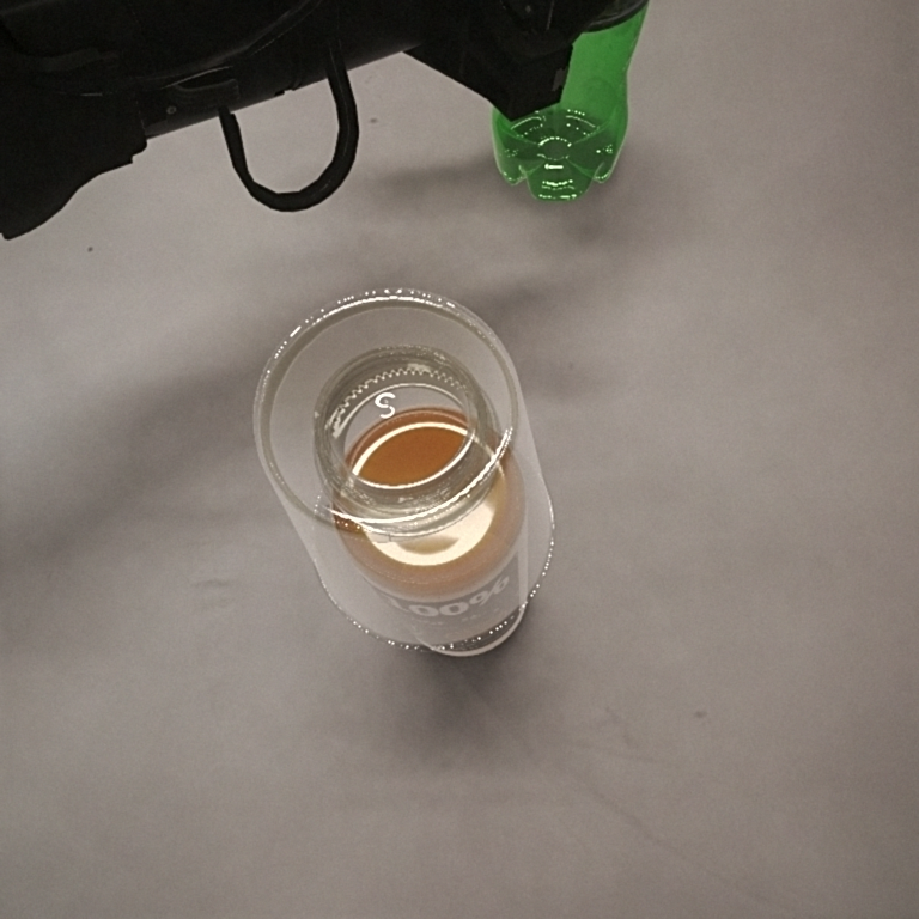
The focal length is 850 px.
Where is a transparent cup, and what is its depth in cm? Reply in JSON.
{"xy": [406, 382], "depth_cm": 17.1}
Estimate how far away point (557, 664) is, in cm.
33.3
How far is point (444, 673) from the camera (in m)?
0.336
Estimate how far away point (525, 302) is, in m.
0.388
